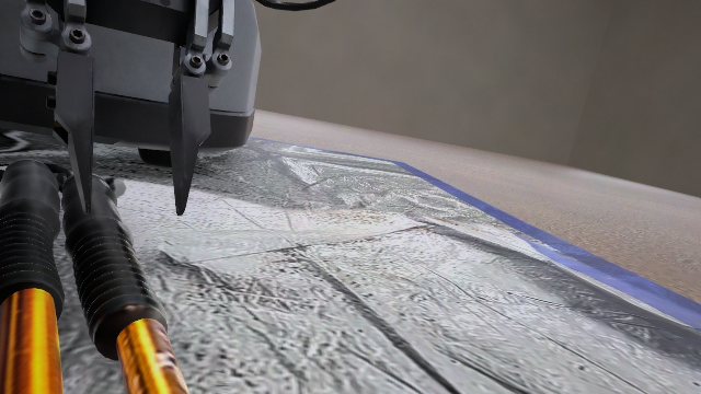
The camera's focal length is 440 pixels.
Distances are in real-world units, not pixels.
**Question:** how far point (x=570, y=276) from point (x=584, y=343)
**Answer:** Approximately 162 mm.

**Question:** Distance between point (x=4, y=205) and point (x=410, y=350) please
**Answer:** It comes to 246 mm.

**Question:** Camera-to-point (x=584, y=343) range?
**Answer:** About 289 mm.

